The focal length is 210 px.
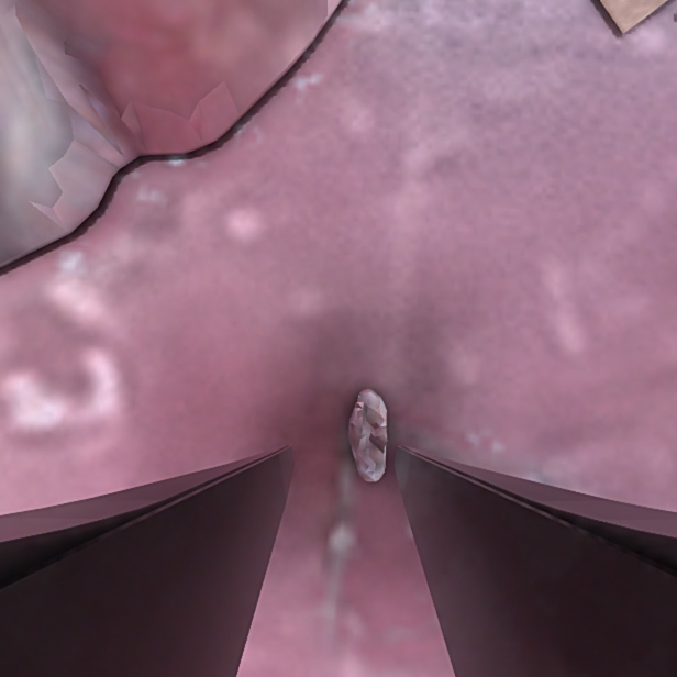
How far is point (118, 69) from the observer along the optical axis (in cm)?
9.6

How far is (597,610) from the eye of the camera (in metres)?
0.018

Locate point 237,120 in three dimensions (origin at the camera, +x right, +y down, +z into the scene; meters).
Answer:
(-0.050, -0.110, 0.111)

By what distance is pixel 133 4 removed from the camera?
0.327 ft

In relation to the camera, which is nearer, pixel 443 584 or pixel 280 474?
pixel 443 584

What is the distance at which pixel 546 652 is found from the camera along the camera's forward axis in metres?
0.023

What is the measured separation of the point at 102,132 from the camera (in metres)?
0.100

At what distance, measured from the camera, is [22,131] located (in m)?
0.095

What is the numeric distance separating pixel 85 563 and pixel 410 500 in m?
0.073

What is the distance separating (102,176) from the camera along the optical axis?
109 millimetres

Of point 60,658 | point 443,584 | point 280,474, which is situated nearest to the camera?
point 60,658

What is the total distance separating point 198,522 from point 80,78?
165 mm

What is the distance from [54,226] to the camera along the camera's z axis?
106 mm

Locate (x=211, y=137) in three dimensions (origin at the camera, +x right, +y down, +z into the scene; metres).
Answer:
(-0.062, -0.099, 0.109)

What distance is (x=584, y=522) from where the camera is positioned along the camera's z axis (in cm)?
2.0

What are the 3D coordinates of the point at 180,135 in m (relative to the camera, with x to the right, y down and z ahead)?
(-0.075, -0.097, 0.106)

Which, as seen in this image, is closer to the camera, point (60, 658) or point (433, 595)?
point (60, 658)

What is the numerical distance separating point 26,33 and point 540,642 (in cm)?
20.5

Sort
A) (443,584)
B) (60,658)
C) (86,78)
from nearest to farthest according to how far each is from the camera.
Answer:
(60,658) < (443,584) < (86,78)

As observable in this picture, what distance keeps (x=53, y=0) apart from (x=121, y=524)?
0.654ft

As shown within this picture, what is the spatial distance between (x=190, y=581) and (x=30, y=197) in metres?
0.166

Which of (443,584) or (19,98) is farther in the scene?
(19,98)
